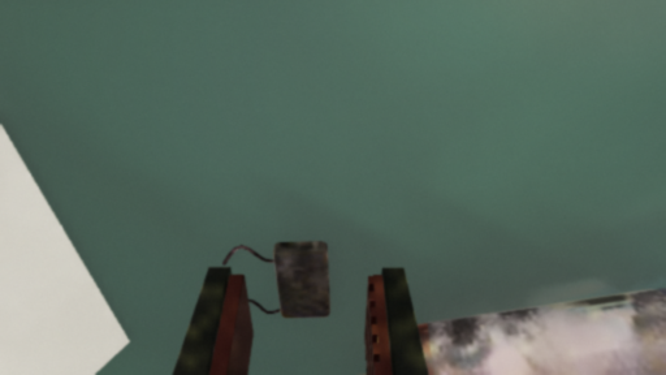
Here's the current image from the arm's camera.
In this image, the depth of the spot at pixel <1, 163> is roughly 13.8cm.
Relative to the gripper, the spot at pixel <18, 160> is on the left.
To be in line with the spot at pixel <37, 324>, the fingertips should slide 9.4cm to the left.
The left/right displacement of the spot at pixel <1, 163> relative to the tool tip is 8.2cm to the left.
